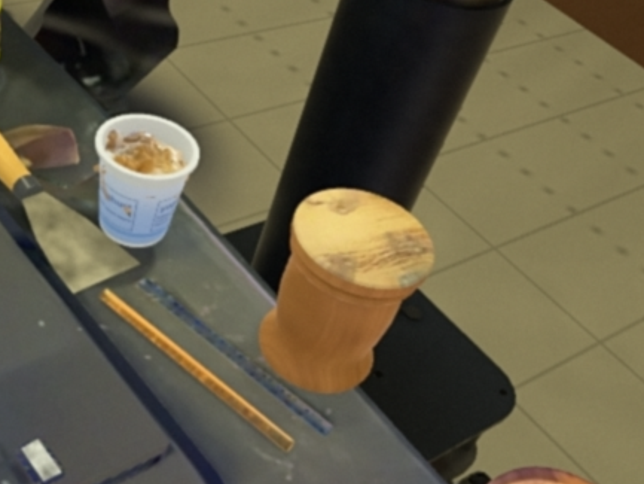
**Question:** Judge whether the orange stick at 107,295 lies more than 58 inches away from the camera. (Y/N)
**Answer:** N.

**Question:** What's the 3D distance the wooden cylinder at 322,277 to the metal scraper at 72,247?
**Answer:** 8.1 inches.

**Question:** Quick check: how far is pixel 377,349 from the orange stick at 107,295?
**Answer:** 30.3 inches.

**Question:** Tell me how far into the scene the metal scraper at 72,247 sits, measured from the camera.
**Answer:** 25.7 inches.

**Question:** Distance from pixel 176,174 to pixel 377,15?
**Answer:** 13.4 inches.

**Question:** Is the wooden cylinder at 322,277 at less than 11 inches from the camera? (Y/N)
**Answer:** N.

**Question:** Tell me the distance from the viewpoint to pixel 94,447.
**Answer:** 20.0 inches.

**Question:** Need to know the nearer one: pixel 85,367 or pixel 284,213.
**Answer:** Pixel 85,367.

